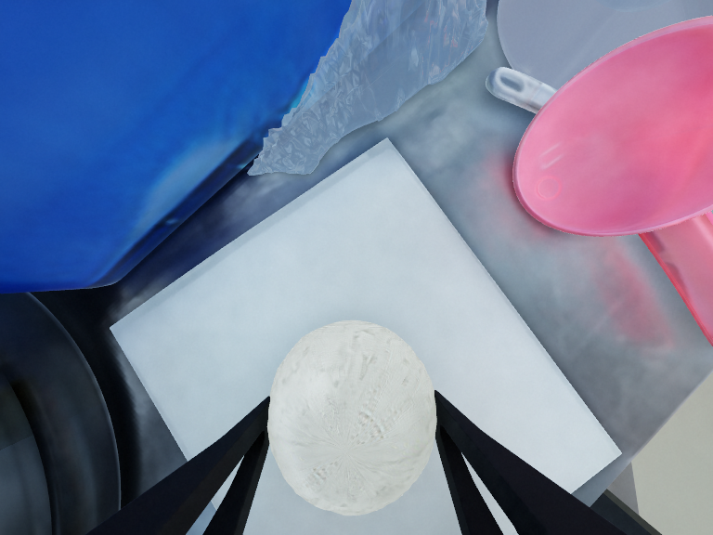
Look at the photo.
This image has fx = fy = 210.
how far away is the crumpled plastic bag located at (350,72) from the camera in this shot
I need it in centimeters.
13.6 cm
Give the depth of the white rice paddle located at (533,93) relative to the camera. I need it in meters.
0.151 m
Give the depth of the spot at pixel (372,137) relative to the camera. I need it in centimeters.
16.8 cm
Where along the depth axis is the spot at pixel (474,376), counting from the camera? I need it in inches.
5.9 in
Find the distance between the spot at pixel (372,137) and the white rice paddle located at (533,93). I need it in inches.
4.6 in
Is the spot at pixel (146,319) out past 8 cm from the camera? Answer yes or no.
Yes
